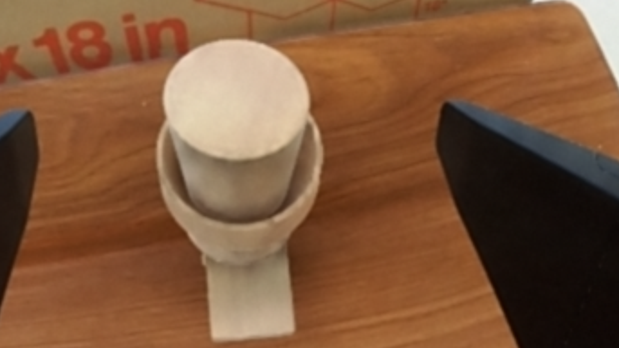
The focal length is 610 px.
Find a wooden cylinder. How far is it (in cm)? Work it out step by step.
Location: (258, 130)
Edges: (175, 149), (308, 111)
Span in the image = √((308 − 175)² + (149 − 111)²) = 138 px
Real span ≈ 3.0 cm
Distance = focal length × real span / span in the image = 610 × 3.0 / 138 = 13.3 cm
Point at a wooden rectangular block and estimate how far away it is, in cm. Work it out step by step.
Location: (253, 303)
Edges: (207, 298), (290, 289)
Span in the image = √((290 − 207)² + (298 − 289)²) = 83 px
Real span ≈ 2.9 cm
Distance = focal length × real span / span in the image = 610 × 2.9 / 83 = 21.3 cm
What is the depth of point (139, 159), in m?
0.293
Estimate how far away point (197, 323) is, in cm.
25.5
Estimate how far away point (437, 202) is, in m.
0.277
